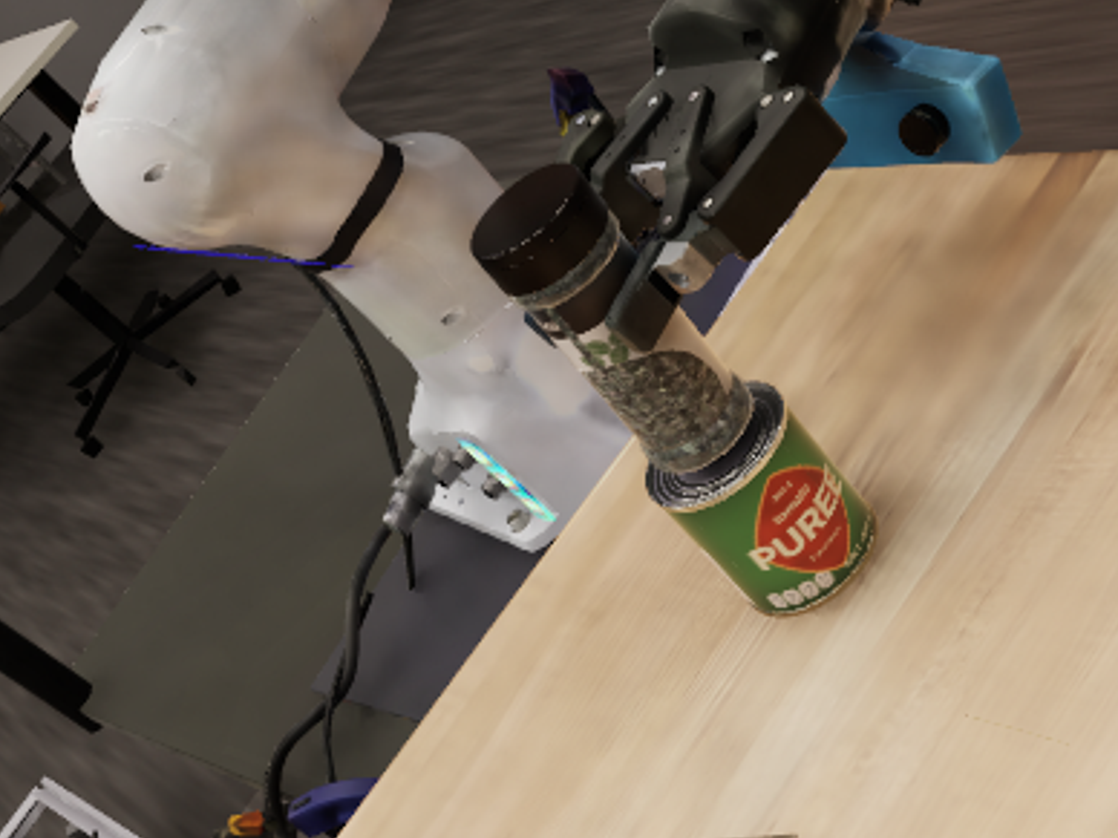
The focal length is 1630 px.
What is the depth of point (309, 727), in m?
1.043
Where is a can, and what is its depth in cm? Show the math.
Location: (808, 508)
Endpoints: (708, 558), (829, 456)
Apparent span = √((829 - 708)² + (558 - 456)²) = 158 px
Physical span ≈ 6.4 cm
Depth = focal length × physical span / apparent span = 1630 × 6.4 / 158 = 66.0 cm
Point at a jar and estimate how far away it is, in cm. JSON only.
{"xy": [695, 390], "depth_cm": 62.3}
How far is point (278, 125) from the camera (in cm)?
82.4
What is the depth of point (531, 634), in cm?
79.4
